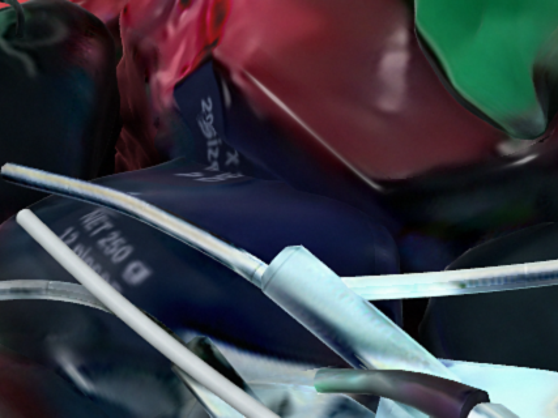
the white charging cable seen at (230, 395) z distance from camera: 39.0 cm
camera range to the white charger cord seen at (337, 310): 45.0 cm
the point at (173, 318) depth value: 49.8 cm
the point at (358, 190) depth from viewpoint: 51.3 cm
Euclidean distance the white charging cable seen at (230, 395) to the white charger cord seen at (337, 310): 6.4 cm
